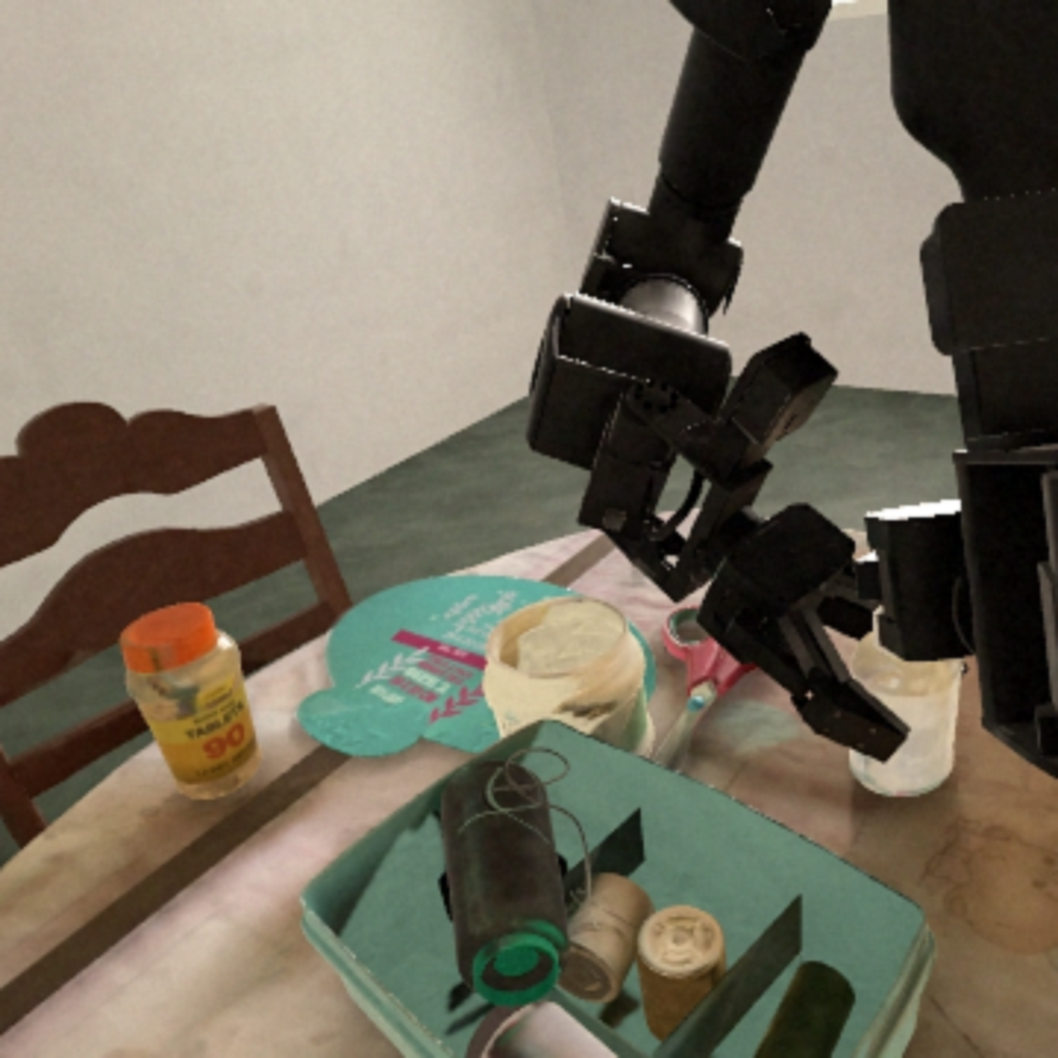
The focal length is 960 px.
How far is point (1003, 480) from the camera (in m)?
0.314
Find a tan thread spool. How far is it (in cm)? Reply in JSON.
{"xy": [697, 962], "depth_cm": 37.6}
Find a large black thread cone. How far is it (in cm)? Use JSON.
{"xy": [509, 944], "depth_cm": 35.8}
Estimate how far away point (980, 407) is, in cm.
30.0
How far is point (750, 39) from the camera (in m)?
0.619
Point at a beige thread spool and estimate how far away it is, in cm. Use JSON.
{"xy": [595, 953], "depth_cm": 39.9}
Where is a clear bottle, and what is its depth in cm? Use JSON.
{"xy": [216, 750], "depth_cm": 55.0}
